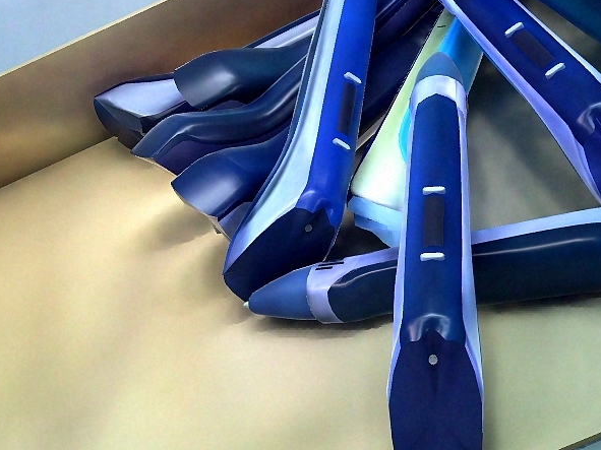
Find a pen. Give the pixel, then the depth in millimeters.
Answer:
(446,347), 436 millimeters

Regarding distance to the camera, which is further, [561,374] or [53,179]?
[53,179]

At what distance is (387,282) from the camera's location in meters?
0.511

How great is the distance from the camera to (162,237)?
627 millimetres

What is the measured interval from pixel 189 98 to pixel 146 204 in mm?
57

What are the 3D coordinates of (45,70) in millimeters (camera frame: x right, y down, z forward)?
(-117, -71, 692)

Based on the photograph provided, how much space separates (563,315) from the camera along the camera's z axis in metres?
0.487

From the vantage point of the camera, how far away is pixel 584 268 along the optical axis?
47.9 centimetres

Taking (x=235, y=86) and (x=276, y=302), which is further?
(x=235, y=86)

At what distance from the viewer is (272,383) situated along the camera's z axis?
522mm

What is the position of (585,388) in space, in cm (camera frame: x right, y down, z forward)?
(8.5, 4.9, 45.7)

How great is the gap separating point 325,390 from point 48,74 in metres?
0.256

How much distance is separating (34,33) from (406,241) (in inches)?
68.26

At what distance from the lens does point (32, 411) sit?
0.568 meters

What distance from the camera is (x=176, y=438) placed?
520mm

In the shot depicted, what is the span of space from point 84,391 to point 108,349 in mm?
22

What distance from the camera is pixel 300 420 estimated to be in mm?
500

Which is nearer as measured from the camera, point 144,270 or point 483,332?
point 483,332
